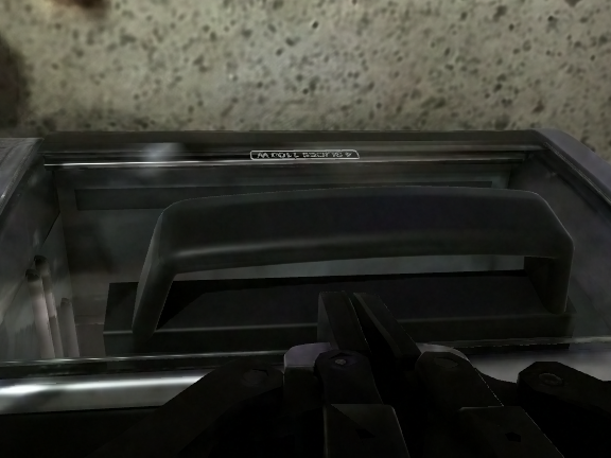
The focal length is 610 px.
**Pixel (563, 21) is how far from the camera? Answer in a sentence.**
It's 0.390 metres away.

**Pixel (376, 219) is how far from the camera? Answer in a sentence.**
It's 0.194 metres away.

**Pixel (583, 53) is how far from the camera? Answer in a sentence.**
It's 0.401 metres away.

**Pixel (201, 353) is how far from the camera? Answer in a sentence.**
It's 0.212 metres away.

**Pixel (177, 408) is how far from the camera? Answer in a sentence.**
It's 0.107 metres away.

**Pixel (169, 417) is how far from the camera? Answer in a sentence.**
It's 0.105 metres away.

